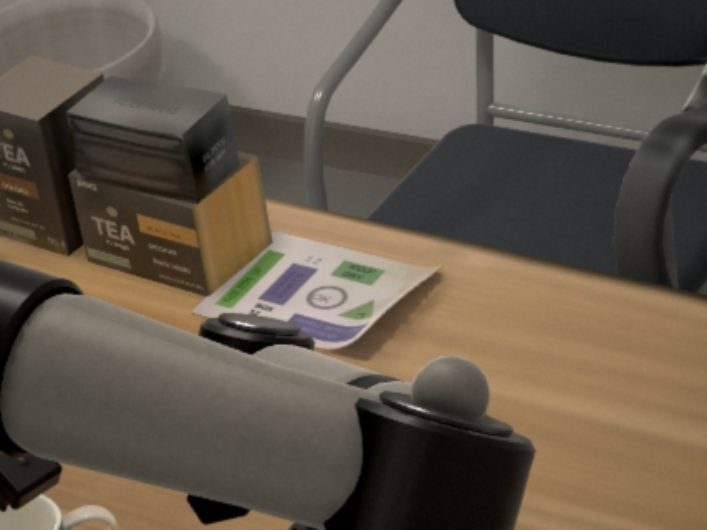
Compute the depth of the colored paper leaflet @ (355, 284) in camera coordinates. 2.54m
What's the straight distance from the black box @ (176, 123) over to the colored paper leaflet @ (355, 284)? 0.21m
Which is closer to where the photo was taken from, the black box @ (176, 123) or the office chair @ (641, 222)? the black box
Taking pixel (70, 383) as the closer one, how much farther is pixel (530, 189)? 2.09m
How long would a straight line from pixel (37, 111) to the office chair @ (641, 222) be? 0.66m
camera to pixel (136, 371) longer than camera to the dark tea box @ (144, 226)? Return a boolean. false
Tell me the distance from the viewpoint to pixel (610, 2). 3.37m
